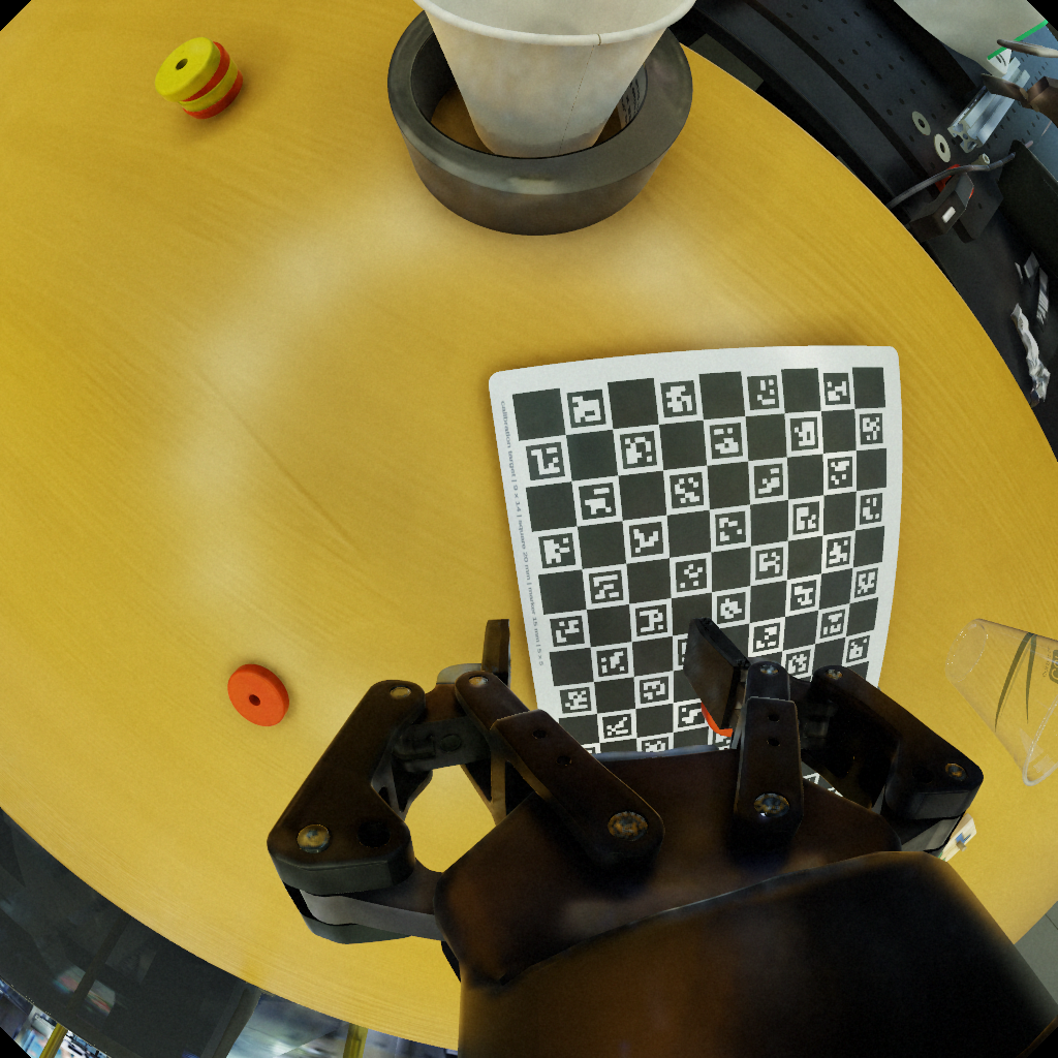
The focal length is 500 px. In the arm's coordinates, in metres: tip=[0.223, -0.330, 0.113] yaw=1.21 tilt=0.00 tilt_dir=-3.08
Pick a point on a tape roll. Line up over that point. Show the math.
Tape roll: pixel (579, 176)
Going straight down, the gripper lands at: (577, 583)
Error right in the image ≈ -0.008 m
Error up in the image ≈ 0.164 m
Image right, in the arm's axes = (cos(yaw), sin(yaw)) = (cos(1.21), sin(1.21)) = (0.353, 0.936)
Image up, in the arm's axes = (-sin(yaw), cos(yaw)) = (-0.936, 0.353)
Move = error right × image right + error up × image up = -0.008 × (0.353, 0.936) + 0.164 × (-0.936, 0.353) = (-0.156, 0.050) m
Target = tip + move = (0.223, -0.330) + (-0.156, 0.050) = (0.067, -0.280) m
Length of the move = √((-0.156)² + 0.050²) = 0.164 m
Lined up already (within 0.02 m)? 0.164 ≥ 0.02, so no
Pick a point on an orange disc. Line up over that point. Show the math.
Orange disc: pixel (245, 687)
Going straight down, the gripper lands at: (577, 583)
Error right in the image ≈ -0.176 m
Error up in the image ≈ -0.066 m
Image right, in the arm's axes = (cos(yaw), sin(yaw)) = (cos(1.21), sin(1.21)) = (0.353, 0.936)
Image up, in the arm's axes = (-sin(yaw), cos(yaw)) = (-0.936, 0.353)
Move = error right × image right + error up × image up = -0.176 × (0.353, 0.936) + (-0.066) × (-0.936, 0.353) = (0.000, -0.188) m
Target = tip + move = (0.223, -0.330) + (0.000, -0.188) = (0.223, -0.518) m
Length of the move = √(0.000² + (-0.188)²) = 0.188 m
Lined up already (within 0.02 m)? 0.188 ≥ 0.02, so no
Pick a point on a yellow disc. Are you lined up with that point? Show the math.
Yellow disc: pixel (189, 74)
Going straight down, the gripper lands at: (577, 583)
Error right in the image ≈ -0.190 m
Error up in the image ≈ 0.255 m
Image right, in the arm's axes = (cos(yaw), sin(yaw)) = (cos(1.21), sin(1.21)) = (0.353, 0.936)
Image up, in the arm's axes = (-sin(yaw), cos(yaw)) = (-0.936, 0.353)
Move = error right × image right + error up × image up = -0.190 × (0.353, 0.936) + 0.255 × (-0.936, 0.353) = (-0.306, -0.088) m
Target = tip + move = (0.223, -0.330) + (-0.306, -0.088) = (-0.083, -0.418) m
Length of the move = √((-0.306)² + (-0.088)²) = 0.318 m
Lined up (within 0.02 m)? 0.318 ≥ 0.02, so no
